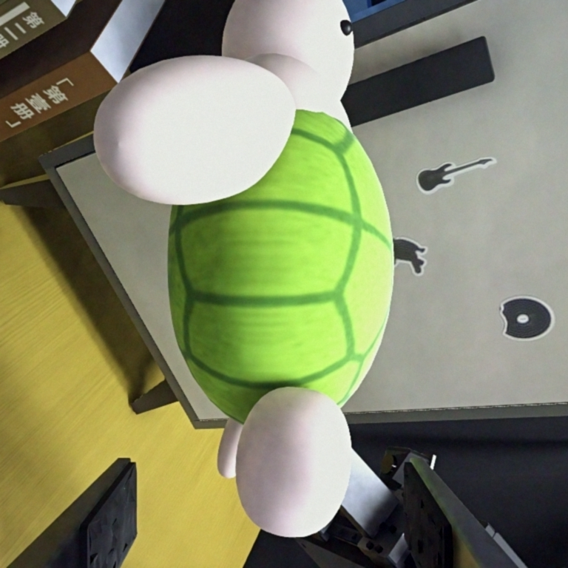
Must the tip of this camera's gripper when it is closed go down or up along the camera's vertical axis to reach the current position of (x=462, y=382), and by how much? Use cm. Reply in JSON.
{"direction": "down", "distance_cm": 3.2}

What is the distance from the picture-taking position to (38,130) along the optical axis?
0.777 meters

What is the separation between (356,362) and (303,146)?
9.2 centimetres

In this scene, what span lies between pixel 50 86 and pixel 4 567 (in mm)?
531

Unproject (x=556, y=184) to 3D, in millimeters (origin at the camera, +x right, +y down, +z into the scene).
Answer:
(211, -77, 438)

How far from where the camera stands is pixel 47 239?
2.498ft

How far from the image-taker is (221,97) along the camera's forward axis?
16.5cm

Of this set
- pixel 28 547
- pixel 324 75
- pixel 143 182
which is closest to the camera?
pixel 28 547

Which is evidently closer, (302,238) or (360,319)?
(302,238)

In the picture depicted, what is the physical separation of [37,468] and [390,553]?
0.562 m

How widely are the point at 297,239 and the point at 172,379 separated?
568 millimetres

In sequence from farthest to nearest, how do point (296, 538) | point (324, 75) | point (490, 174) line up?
point (490, 174) → point (296, 538) → point (324, 75)

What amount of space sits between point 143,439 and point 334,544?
1.892 ft

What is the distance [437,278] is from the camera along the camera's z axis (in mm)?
518

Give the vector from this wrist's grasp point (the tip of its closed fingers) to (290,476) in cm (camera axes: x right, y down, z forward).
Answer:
(0.6, 0.0, 1.9)

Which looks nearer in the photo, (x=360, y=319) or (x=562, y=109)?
(x=360, y=319)

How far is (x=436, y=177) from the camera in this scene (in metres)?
0.470

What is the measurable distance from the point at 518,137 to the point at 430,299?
167mm

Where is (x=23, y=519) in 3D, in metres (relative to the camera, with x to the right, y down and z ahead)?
(-0.309, 0.279, 0.671)

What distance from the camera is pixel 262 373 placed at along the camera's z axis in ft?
0.722

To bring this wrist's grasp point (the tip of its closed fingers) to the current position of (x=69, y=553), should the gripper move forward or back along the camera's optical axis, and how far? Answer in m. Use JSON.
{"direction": "back", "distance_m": 0.050}

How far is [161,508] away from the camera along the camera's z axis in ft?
2.822

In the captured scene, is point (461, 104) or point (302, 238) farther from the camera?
point (461, 104)

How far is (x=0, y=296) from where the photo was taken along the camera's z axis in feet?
2.265

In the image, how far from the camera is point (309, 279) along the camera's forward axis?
8.30 inches

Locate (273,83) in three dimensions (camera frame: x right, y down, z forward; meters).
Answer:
(-0.004, -0.076, 0.213)

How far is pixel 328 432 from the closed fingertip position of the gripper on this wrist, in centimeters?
3.6
